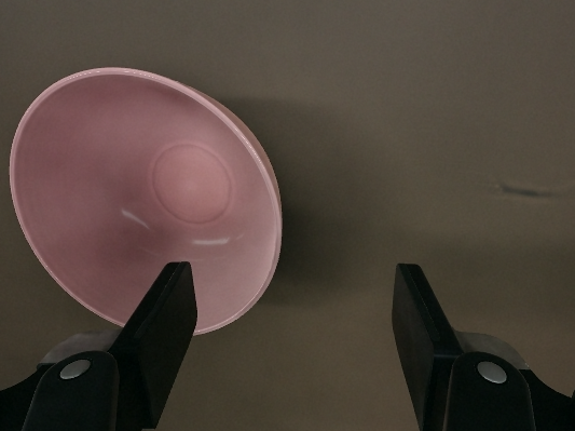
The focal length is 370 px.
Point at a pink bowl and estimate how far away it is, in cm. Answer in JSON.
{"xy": [139, 207], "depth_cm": 20.6}
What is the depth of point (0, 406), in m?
0.06
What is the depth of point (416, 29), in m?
0.16
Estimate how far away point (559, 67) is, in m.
0.16
